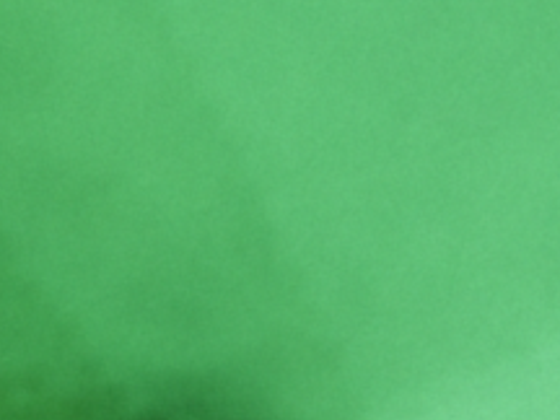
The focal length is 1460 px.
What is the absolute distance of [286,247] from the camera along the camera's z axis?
0.292 feet

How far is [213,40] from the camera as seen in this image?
77mm

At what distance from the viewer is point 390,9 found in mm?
78

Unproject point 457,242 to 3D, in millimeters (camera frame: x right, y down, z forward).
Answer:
(11, 2, 92)

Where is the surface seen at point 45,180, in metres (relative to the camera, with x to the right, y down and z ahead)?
(-0.013, -0.002, 0.082)

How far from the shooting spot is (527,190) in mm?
90

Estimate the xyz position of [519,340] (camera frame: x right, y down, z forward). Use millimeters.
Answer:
(16, 9, 99)

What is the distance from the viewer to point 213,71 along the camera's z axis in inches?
3.10

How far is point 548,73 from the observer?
8.4 cm

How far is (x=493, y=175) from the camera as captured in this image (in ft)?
0.29

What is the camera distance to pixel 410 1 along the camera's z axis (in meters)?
0.08

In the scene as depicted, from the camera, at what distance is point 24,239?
85mm
